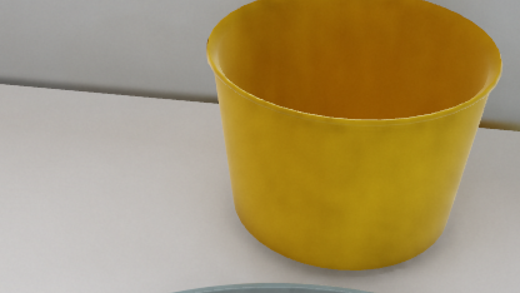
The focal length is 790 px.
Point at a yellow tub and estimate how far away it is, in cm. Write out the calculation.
Location: (324, 137)
Edge pixels: (222, 129), (477, 129)
Size in pixels = 477 − 222 = 255 px
Actual size ≈ 11.7 cm
Depth = focal length × actual size / size in pixels = 790 × 11.7 / 255 = 36.2 cm
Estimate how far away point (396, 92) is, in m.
0.453
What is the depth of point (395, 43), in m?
0.444
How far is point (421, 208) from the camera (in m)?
0.368
